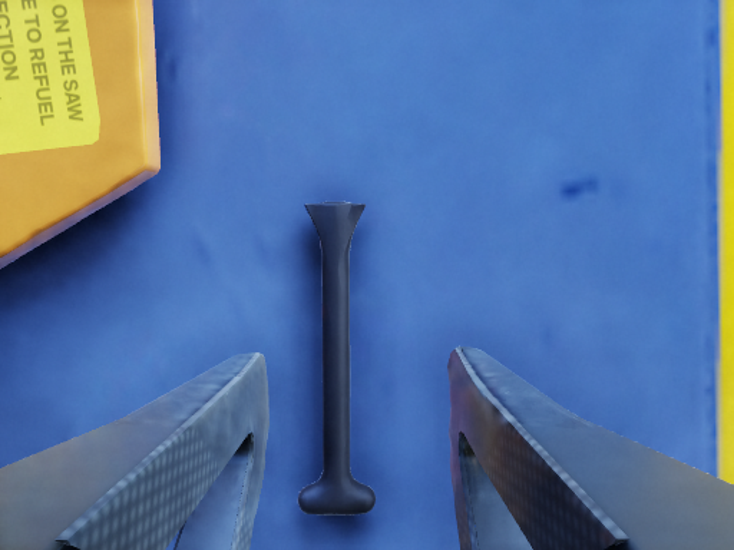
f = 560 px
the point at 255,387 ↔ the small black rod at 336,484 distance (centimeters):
3.3
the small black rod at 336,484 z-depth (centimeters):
10.8
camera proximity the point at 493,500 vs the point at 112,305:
point at 493,500
